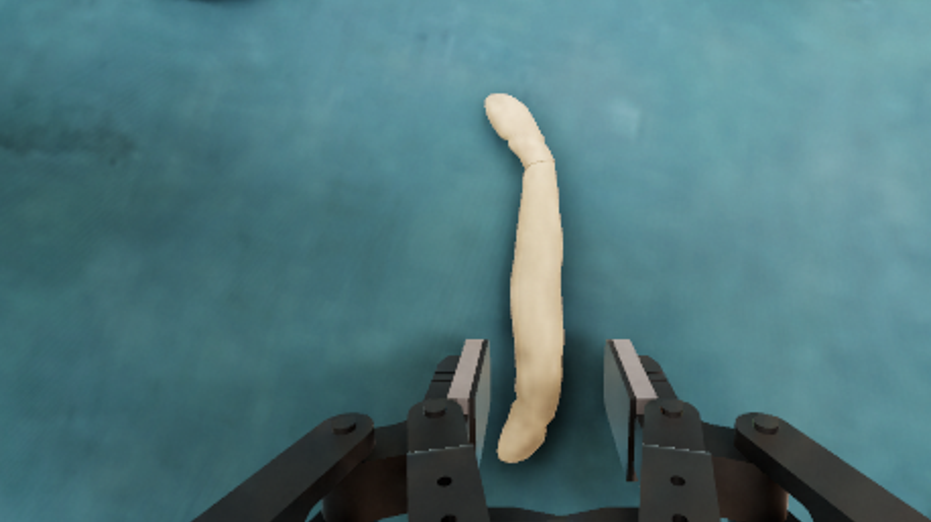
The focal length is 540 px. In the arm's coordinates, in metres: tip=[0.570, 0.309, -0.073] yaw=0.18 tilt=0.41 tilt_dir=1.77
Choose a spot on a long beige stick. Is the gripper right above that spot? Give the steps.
Long beige stick: at (527, 427)
Going straight down, the gripper lands at: (546, 374)
Offset right in the picture ≈ -0.006 m
Offset up in the picture ≈ -0.016 m
Picture right, in the arm's axes = (cos(yaw), sin(yaw)) = (cos(0.18), sin(0.18)) = (0.984, 0.179)
Picture up, in the arm's axes = (-sin(yaw), cos(yaw)) = (-0.179, 0.984)
Move = offset right · picture right + offset up · picture up = -0.006 · (0.984, 0.179) + (-0.016) · (-0.179, 0.984) = (-0.003, -0.017) m
New position = tip + move = (0.570, 0.309) + (-0.003, -0.017) = (0.567, 0.292) m
Distance to move = √((-0.003)² + (-0.017)²) = 0.017 m
Lined up (within 0.02 m)? 0.017 < 0.02, so yes
